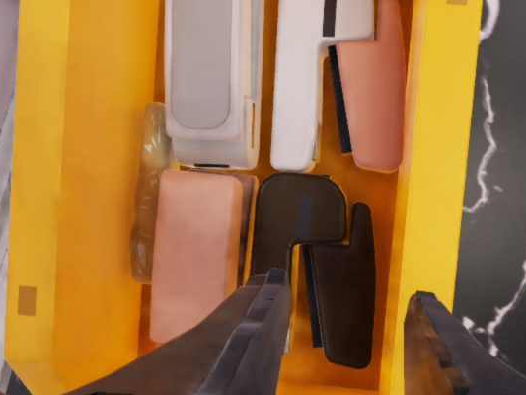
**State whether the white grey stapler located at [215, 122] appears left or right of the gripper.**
Left.

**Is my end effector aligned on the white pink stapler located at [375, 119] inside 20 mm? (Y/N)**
N.

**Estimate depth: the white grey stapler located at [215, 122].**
214 mm.

